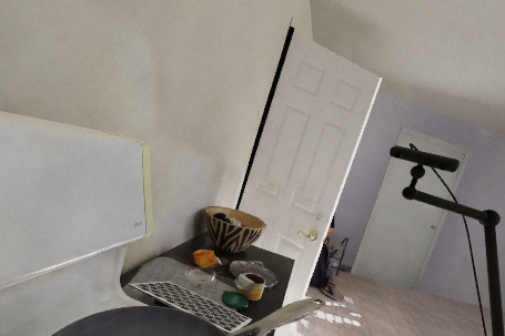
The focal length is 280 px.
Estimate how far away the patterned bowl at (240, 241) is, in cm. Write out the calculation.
Real size ≈ 24.6 cm
Edges: (205, 224), (258, 237)
Apparent size = √((258 − 205)² + (237 − 224)²) = 55 px
Depth = focal length × real size ÷ apparent size = 280 × 24.6 ÷ 55 = 125.2 cm
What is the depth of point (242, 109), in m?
1.449
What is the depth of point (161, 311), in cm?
37.1
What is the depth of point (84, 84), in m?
0.558
